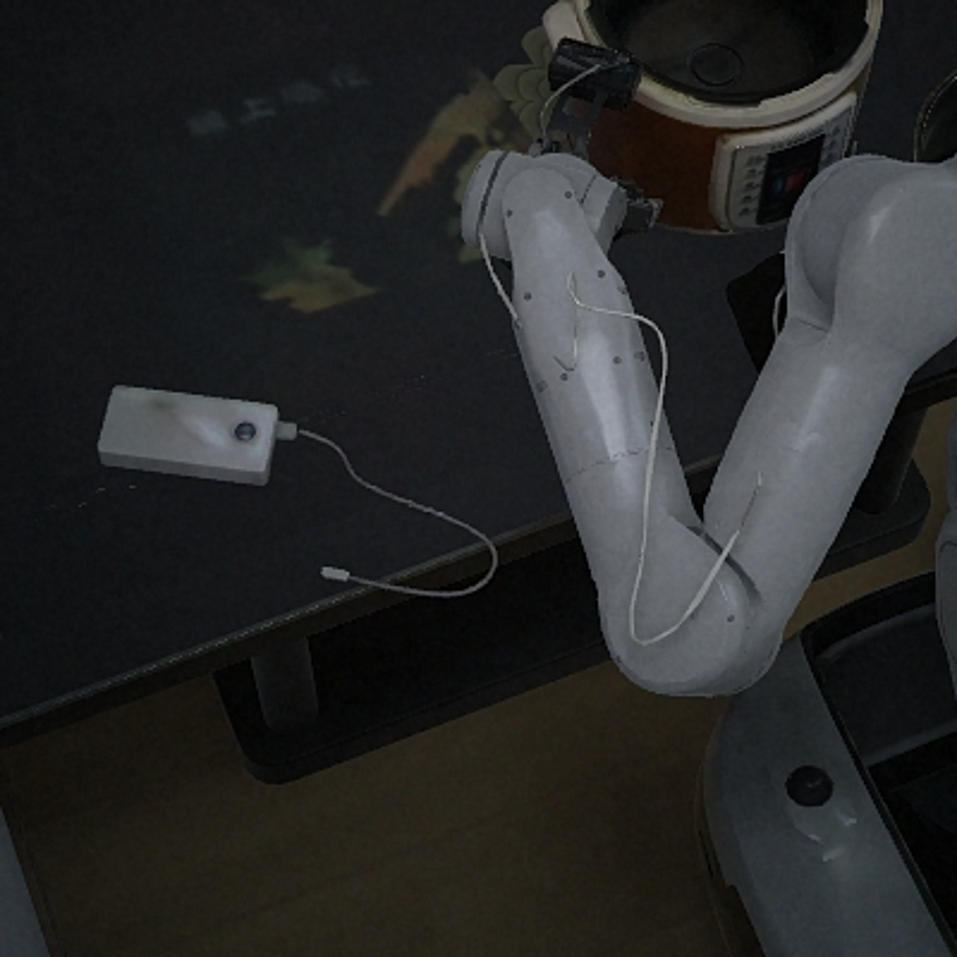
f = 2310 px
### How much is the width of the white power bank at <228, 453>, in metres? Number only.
0.07

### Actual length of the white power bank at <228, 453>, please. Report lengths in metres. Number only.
0.15

